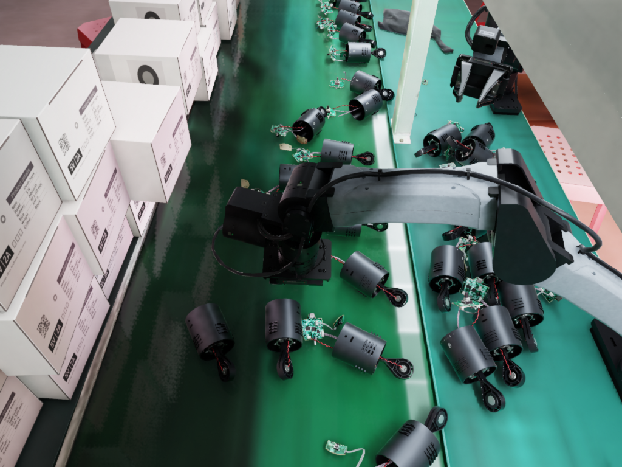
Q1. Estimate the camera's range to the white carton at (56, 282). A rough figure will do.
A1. About 53 cm.

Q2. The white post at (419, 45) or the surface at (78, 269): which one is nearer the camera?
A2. The surface at (78, 269) is the nearer one.

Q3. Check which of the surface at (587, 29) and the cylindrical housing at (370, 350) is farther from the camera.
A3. The cylindrical housing at (370, 350) lies farther out.

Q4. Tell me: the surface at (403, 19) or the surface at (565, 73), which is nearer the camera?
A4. The surface at (565, 73) is closest.

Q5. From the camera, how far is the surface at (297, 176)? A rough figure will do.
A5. 54 cm or so.

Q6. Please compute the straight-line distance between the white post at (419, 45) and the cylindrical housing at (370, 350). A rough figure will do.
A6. Best guess: 62 cm.

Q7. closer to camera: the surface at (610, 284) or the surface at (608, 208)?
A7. The nearer one is the surface at (608, 208).

